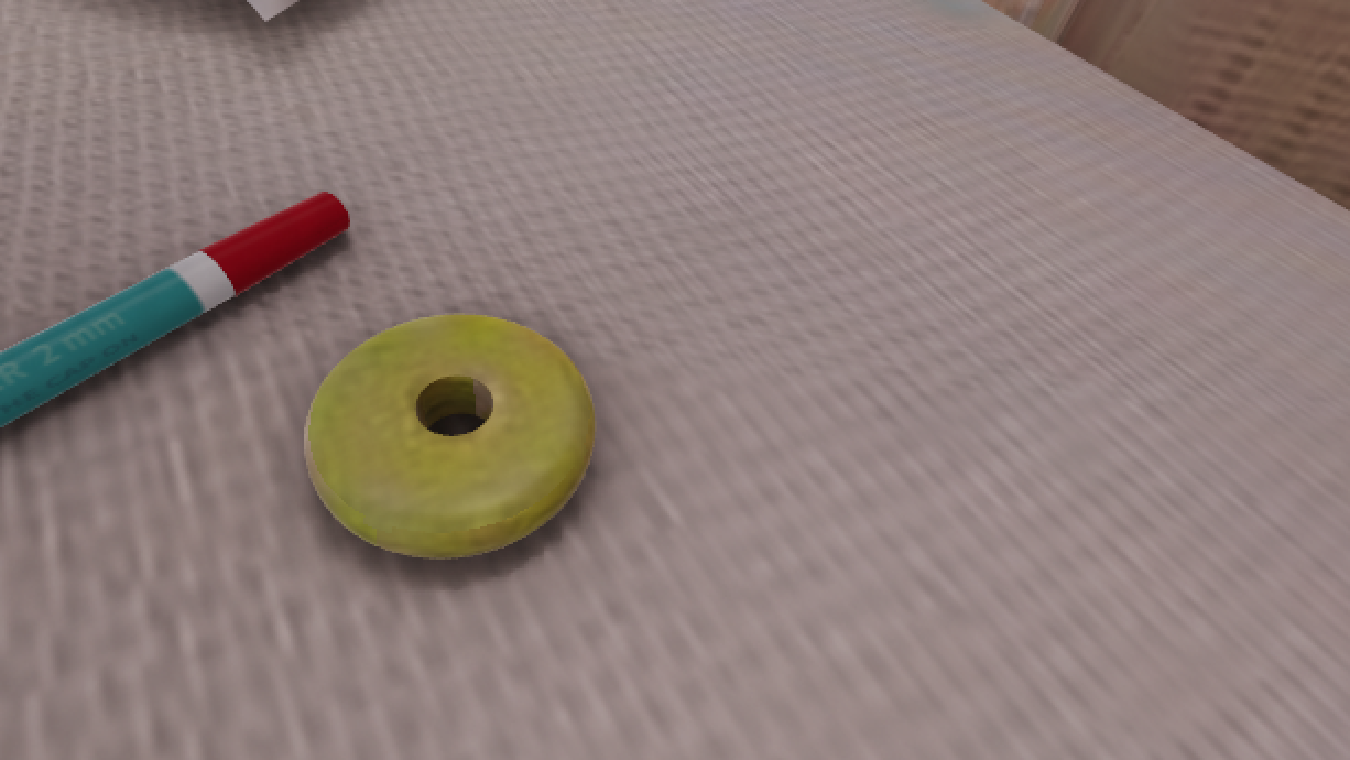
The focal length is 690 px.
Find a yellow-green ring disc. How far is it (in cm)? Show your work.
Location: (534, 417)
Endpoints: (304, 437), (594, 437)
Size in the image = 594 - 304 = 290 px
Actual size ~ 6.5 cm
Distance from the camera = focal length * actual size / size in the image = 690 * 6.5 / 290 = 15.5 cm
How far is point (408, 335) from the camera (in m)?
0.177
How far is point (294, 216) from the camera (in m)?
0.203
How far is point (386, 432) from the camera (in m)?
0.158
